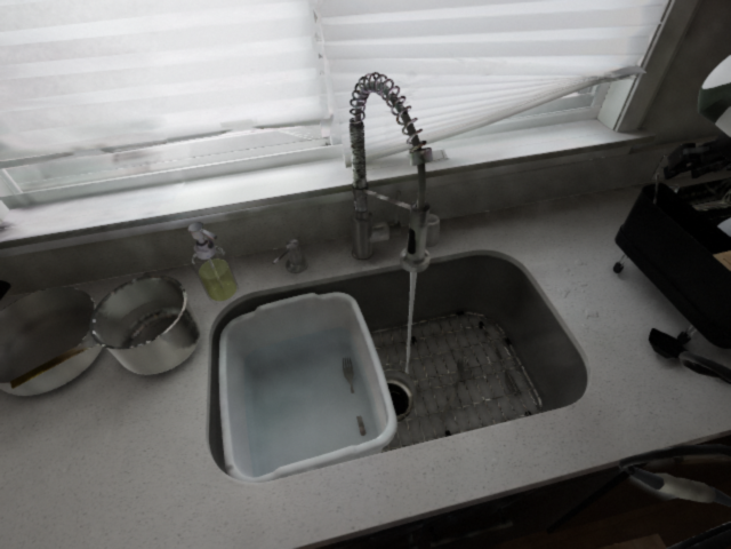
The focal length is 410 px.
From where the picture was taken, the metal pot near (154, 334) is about 841mm away.
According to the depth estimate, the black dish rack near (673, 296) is 768mm from the camera.
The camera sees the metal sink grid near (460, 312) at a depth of 1113mm.
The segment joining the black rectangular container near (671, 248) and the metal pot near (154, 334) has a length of 1014mm.
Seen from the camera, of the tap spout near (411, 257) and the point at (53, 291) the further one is the point at (53, 291).
